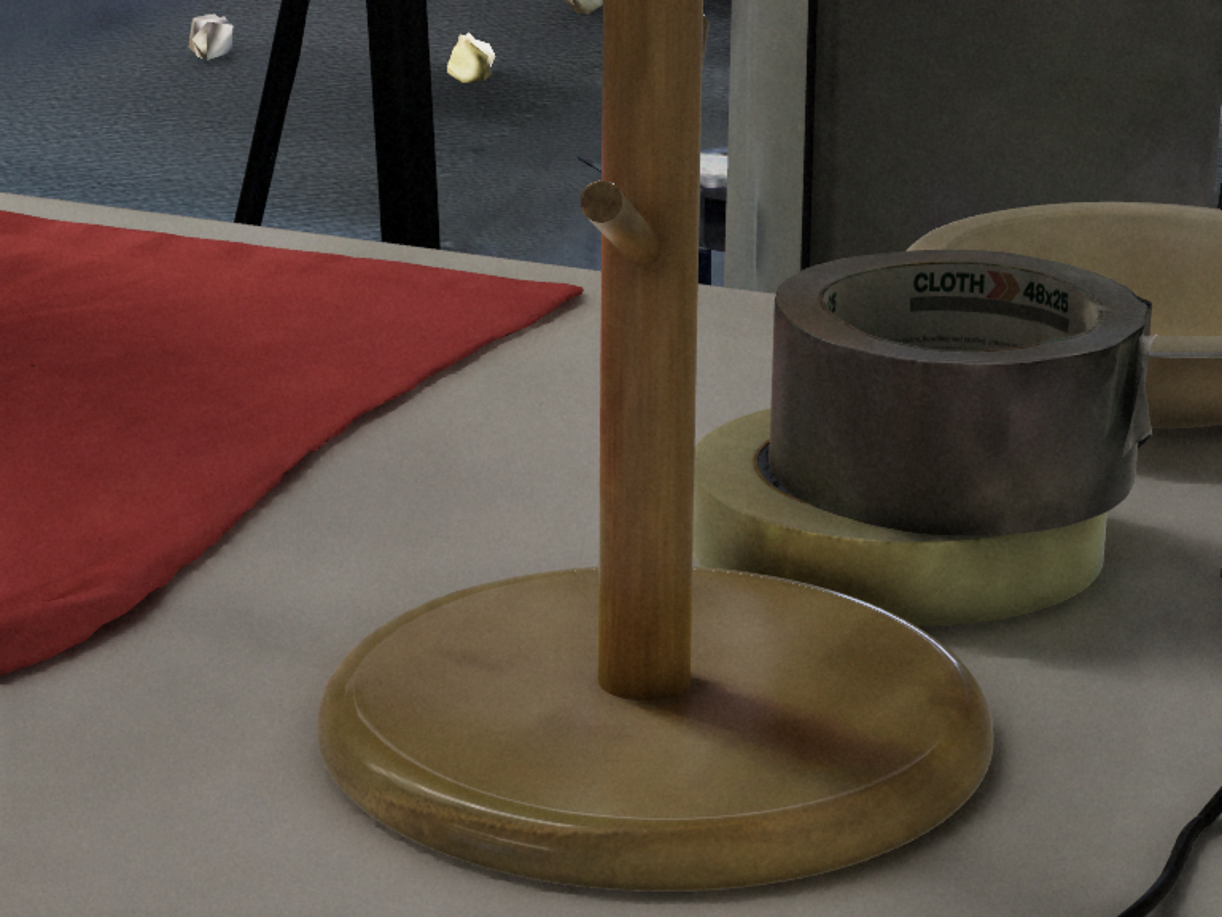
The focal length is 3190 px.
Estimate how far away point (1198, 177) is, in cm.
182.8
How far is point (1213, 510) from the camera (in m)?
0.937
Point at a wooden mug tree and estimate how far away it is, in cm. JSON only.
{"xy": [444, 706], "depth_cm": 77.3}
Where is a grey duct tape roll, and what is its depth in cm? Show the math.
Pixel: (960, 429)
Endpoints: (771, 386), (1147, 398)
Apparent span = √((1147 - 771)² + (398 - 386)²) = 376 px
Real span ≈ 10.2 cm
Depth = focal length × real span / apparent span = 3190 × 10.2 / 376 = 86.5 cm
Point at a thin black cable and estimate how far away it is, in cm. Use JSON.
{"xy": [1176, 866], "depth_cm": 71.9}
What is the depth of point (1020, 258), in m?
0.920
